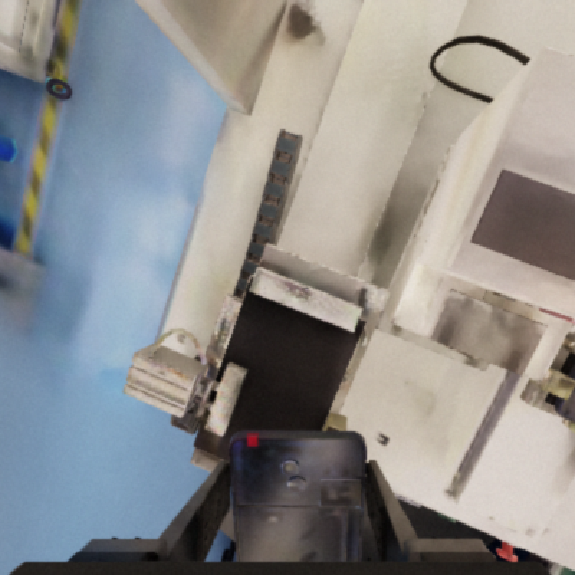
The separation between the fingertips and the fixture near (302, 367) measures ten centimetres.
